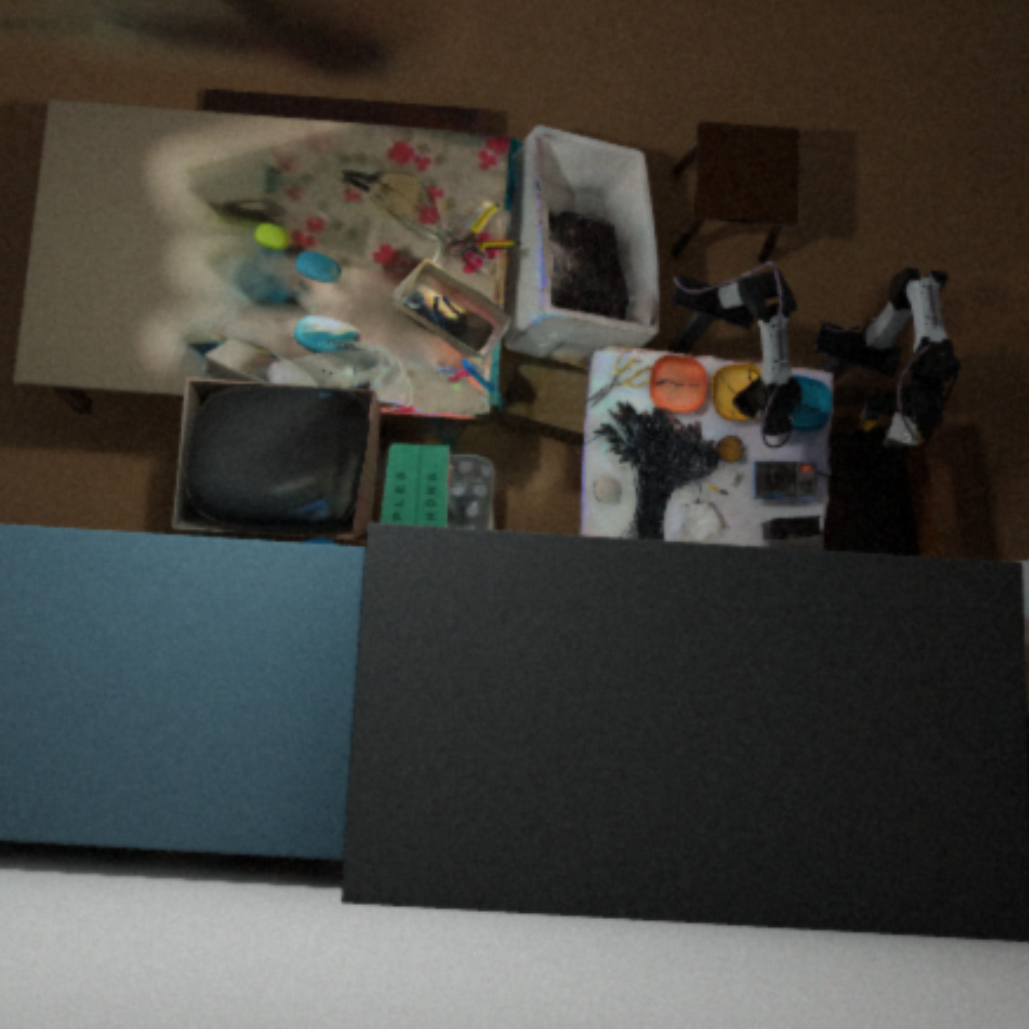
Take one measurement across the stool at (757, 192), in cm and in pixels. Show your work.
True size ≈ 27.7 cm
Endpoints: (697, 191), (798, 194)
Apparent size = √((798 − 697)² + (194 − 191)²) = 101 px
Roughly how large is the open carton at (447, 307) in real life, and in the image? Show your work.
True size ≈ 28.3 cm
Endpoints: (405, 278), (498, 342)
Apparent size = √((498 − 405)² + (342 − 278)²) = 113 px
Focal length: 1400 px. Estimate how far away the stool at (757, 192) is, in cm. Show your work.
Distance = focal length × true size ÷ apparent size = 1400 × 27.7 ÷ 101 = 384.0 cm
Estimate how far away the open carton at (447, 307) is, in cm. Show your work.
Distance = focal length × true size ÷ apparent size = 1400 × 28.3 ÷ 113 = 350.6 cm
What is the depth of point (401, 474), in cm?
348.2
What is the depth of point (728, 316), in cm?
352.9
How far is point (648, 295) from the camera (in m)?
3.657
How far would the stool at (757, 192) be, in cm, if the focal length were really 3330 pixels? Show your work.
Distance = focal length × true size ÷ apparent size = 3330 × 27.7 ÷ 101 = 913.3 cm
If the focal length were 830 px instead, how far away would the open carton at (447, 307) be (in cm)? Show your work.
Distance = focal length × true size ÷ apparent size = 830 × 28.3 ÷ 113 = 207.9 cm
